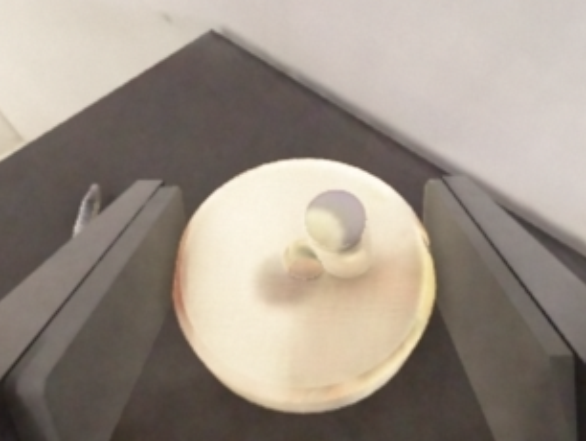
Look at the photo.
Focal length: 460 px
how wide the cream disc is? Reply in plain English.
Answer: Around 0.040 meters across.
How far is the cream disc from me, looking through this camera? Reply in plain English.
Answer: It's roughly 0.065 meters from the lens.
